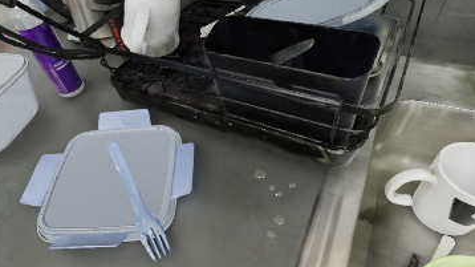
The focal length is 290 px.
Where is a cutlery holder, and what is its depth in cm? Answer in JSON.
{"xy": [327, 67], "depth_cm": 29.5}
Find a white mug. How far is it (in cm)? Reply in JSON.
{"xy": [447, 191], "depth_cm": 35.6}
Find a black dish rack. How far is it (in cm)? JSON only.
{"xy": [212, 75], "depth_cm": 30.8}
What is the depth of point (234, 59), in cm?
27.3
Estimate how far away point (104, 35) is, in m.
0.605
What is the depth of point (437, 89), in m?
0.411
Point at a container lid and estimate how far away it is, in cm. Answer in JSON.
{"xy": [100, 206], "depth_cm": 35.1}
